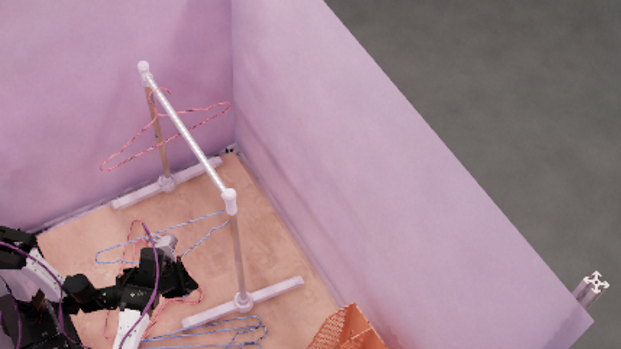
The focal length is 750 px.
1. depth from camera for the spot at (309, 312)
The camera is 2.20 m from the spot at (309, 312).
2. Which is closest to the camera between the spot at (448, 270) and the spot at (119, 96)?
The spot at (448, 270), I think.
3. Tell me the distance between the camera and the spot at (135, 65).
2.03 m.
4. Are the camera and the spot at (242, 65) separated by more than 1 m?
Yes
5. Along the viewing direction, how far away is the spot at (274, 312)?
About 2.19 m.
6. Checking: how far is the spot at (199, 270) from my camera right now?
Its depth is about 2.25 m.
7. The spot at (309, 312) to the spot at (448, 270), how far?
Estimated: 0.74 m.
